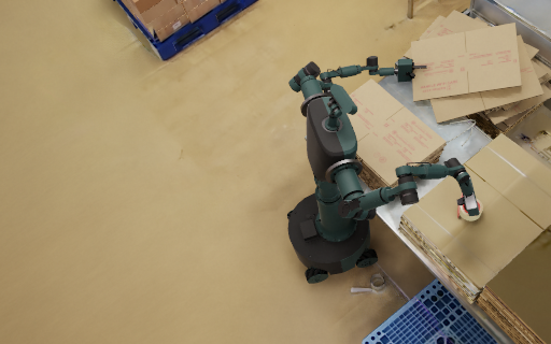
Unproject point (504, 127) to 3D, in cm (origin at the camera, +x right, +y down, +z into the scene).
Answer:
(125.5, -24.5, 294.3)

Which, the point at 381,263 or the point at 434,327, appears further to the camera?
the point at 381,263

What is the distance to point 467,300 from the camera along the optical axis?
2391mm

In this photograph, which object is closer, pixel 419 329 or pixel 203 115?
pixel 419 329

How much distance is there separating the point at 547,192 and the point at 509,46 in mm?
828

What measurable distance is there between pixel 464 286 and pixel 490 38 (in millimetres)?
1347

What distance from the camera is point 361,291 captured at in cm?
326.3

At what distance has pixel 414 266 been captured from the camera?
129.08 inches

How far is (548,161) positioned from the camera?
9.826 feet

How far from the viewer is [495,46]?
282.4 cm

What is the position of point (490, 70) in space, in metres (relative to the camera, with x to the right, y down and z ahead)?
(1.121, -0.531, 2.800)

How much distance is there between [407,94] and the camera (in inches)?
118.62

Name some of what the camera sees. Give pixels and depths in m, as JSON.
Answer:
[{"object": "flat brown cardboard box", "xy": [449, 76], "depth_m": 2.888}]

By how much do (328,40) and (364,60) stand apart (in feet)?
1.196

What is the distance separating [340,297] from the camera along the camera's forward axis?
3.271 meters

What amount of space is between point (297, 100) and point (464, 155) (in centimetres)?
159.0

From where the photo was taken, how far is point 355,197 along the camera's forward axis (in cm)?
222.5

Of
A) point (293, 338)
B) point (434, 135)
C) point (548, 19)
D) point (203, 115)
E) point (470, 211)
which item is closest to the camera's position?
point (470, 211)
